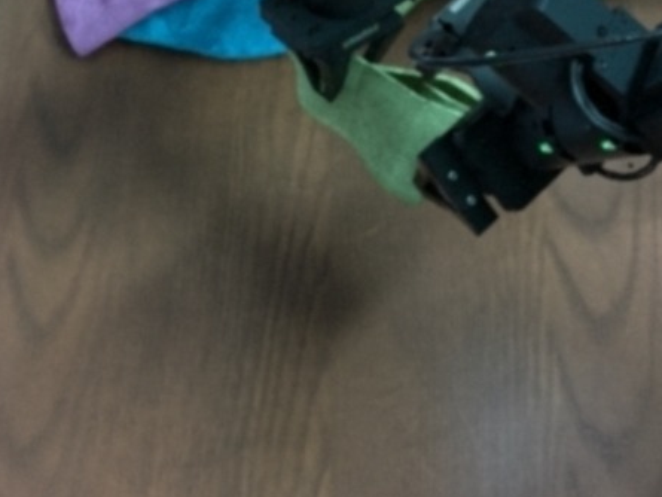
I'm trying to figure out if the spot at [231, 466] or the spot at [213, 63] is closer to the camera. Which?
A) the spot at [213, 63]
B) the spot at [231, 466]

B

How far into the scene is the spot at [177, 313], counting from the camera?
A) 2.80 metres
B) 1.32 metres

B

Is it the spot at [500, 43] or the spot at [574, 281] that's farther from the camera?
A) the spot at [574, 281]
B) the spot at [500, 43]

A

